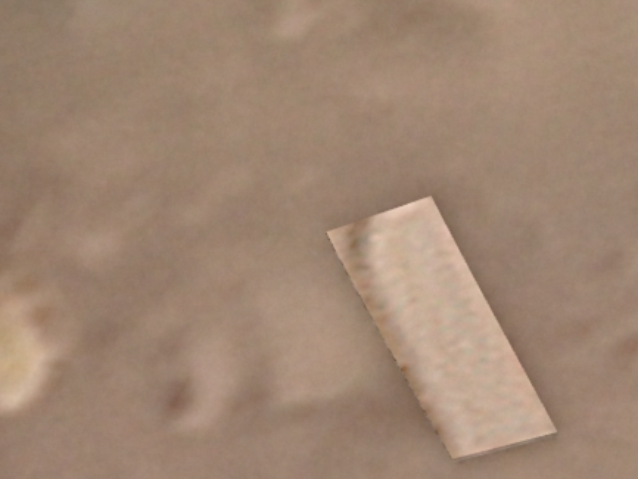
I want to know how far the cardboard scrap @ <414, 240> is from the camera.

The scene depth at the cardboard scrap @ <414, 240> is 1.038 m.

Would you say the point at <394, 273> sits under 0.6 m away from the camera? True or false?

false

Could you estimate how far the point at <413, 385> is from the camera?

The point at <413, 385> is at a depth of 1.018 m.

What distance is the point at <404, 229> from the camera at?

The point at <404, 229> has a depth from the camera of 1.040 m.

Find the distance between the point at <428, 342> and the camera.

The distance between the lens and the point at <428, 342> is 1.024 m.

